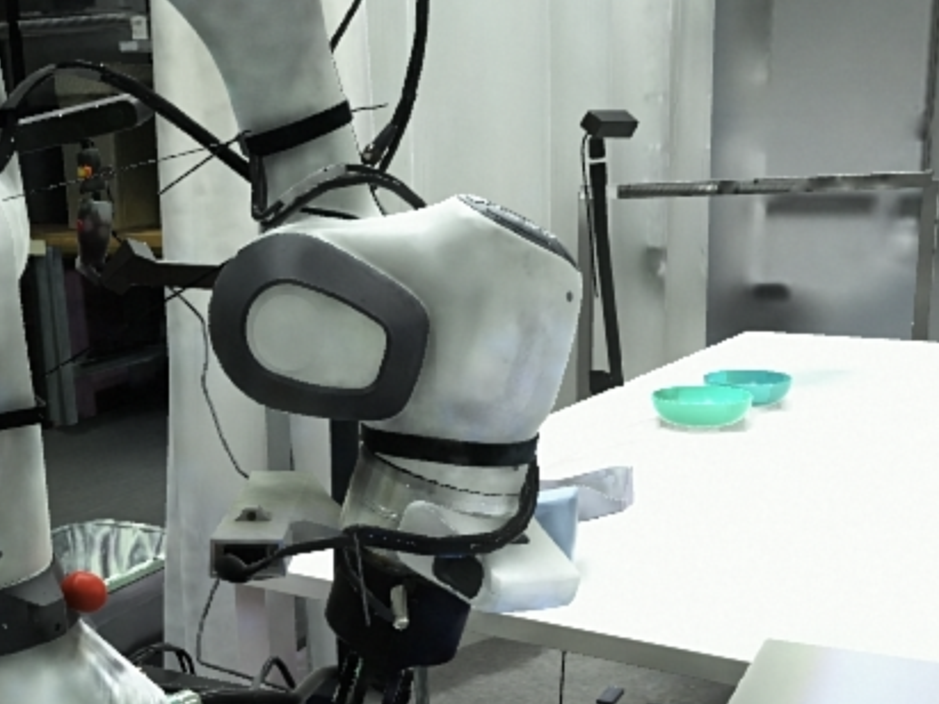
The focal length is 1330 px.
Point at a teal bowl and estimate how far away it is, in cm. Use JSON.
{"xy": [681, 398], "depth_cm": 208.1}
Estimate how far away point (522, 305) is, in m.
0.629
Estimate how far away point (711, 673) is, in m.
1.150
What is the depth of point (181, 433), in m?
1.887
